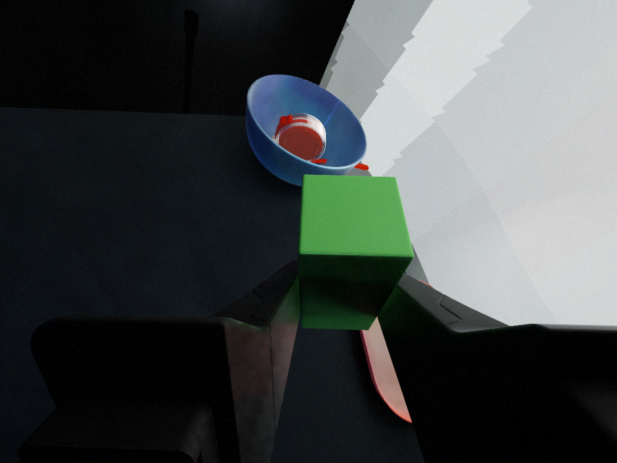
Pick the farther one: the green block near 361,272 or the point at 296,396.
point at 296,396

Which one is closer up, the point at 17,301 or the point at 108,114?
point at 17,301

So how far away from us is the point at 50,314 in this picture (centimeters)? Just the number.
19.2

Taking the point at 102,311 as the closer one, how much farther is the point at 278,231 (centimeters)? Just the number.
10.1

